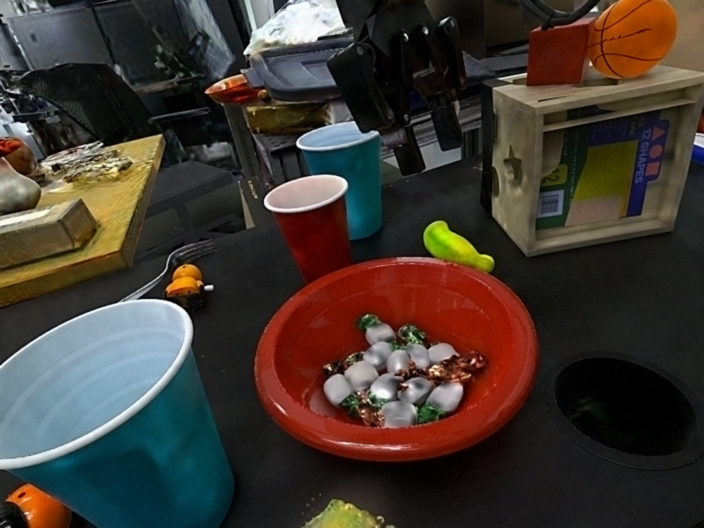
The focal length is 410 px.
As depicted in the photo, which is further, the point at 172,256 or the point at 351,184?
the point at 172,256

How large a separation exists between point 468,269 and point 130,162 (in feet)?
2.520

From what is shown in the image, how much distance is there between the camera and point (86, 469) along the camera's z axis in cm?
16.0

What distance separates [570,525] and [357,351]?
0.540 ft

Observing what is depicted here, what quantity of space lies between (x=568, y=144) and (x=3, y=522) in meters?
0.465

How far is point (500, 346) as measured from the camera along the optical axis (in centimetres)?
26.3

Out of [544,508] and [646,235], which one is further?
[646,235]

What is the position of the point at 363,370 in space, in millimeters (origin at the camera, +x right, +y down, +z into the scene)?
(8, 75, 293)

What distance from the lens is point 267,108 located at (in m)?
0.640

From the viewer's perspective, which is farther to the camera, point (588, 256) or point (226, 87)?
point (226, 87)

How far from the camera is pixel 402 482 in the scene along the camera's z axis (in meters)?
0.236

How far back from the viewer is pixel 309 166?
453 millimetres

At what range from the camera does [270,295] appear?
1.383ft

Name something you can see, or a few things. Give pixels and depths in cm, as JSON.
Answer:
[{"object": "orange toy", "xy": [181, 293], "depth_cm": 41.9}, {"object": "small silver box", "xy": [41, 242], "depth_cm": 52.4}, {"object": "wooden toy box", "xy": [520, 172], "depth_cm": 37.9}]

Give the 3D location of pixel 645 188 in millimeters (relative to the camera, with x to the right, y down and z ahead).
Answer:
(273, -70, 385)

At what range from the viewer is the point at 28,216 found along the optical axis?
55.3 cm

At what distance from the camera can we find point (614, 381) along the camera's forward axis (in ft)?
0.960

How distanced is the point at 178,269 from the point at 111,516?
0.291m
